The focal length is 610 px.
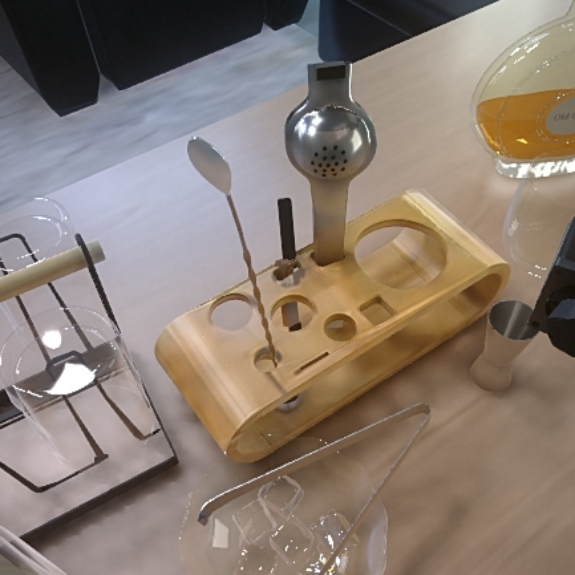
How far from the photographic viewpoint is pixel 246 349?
1.417ft

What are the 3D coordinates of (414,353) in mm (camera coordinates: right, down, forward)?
(105, 55, 498)

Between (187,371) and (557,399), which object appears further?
(557,399)

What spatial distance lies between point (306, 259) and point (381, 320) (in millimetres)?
93

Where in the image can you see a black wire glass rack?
(43, 271)

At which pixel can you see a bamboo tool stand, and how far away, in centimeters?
(207, 359), 42.5 centimeters

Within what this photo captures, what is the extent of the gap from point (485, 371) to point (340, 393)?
0.115 m

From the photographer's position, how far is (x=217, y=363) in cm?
42.2

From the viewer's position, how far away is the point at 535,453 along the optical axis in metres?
0.451

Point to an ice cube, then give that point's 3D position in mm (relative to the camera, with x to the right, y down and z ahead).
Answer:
(283, 488), at (-3, 135, 403)

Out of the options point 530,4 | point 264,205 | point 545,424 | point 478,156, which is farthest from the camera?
point 530,4

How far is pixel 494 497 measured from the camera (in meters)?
0.430

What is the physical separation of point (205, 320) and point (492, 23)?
0.675 metres

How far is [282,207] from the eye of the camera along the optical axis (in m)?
0.470

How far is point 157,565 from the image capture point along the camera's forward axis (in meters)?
0.405

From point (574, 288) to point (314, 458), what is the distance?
0.271 meters

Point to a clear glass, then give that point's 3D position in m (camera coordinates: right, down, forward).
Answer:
(67,400), at (-0.110, 0.057, 0.300)

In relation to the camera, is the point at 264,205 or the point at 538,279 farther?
the point at 264,205

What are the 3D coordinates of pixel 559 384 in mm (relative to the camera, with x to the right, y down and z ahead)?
(219, 78, 489)

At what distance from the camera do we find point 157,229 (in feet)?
2.030

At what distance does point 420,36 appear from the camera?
2.798 feet
